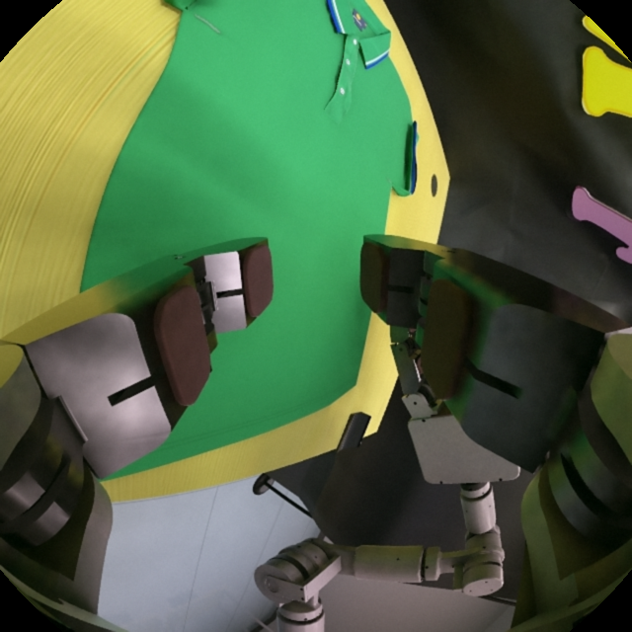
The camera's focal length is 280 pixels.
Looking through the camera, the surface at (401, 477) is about 90.8 centimeters away.
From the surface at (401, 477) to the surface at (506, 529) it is 54.6 centimeters.
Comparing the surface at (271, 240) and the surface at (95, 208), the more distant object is the surface at (271, 240).
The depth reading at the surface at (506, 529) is 70.1 centimeters.
